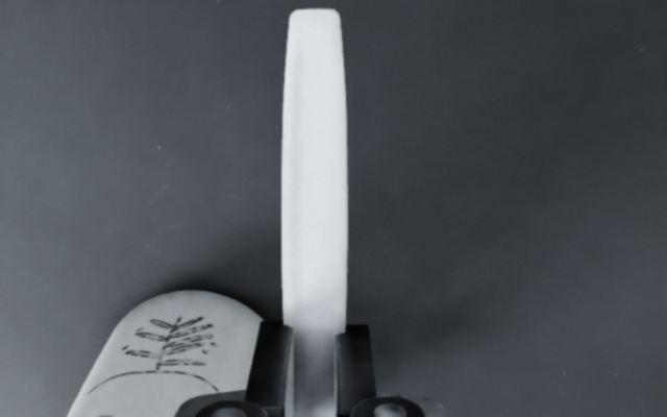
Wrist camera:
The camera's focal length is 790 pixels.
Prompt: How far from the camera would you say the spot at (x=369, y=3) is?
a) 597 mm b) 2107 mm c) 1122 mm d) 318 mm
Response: d)

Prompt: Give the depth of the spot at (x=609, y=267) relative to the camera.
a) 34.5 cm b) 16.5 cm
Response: a)

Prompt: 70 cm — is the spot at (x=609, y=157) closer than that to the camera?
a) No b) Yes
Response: b)

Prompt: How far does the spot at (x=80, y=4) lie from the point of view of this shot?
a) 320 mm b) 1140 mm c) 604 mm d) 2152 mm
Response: a)

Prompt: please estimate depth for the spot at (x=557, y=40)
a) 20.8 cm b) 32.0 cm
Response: b)

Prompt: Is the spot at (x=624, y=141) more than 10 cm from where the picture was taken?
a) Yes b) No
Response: a)

